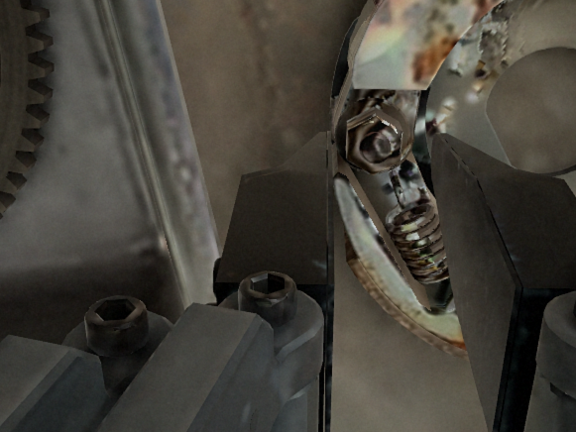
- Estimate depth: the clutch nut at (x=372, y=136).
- 13.4 centimetres
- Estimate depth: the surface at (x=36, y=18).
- 15.0 centimetres
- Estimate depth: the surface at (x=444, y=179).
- 11.7 centimetres
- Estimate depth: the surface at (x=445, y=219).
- 11.5 centimetres
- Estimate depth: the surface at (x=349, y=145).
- 13.6 centimetres
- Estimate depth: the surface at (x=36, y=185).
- 17.1 centimetres
